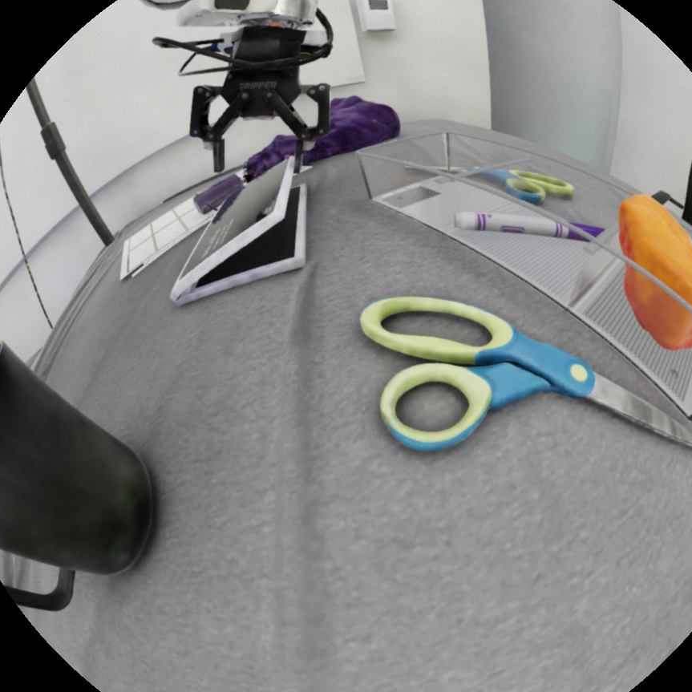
> How much farther from the viewer is the white label sheets @ (171, 219) than the black mug @ (88, 526) in cm? Roughly is fine.
35 centimeters.
> what depth is the black white box @ (260, 227) at
Measure in cm. Roughly is fine.
19 centimeters.
> What's the camera depth reading for the clear case @ (659, 341) in cm? Roughly is fine.
8 centimeters.
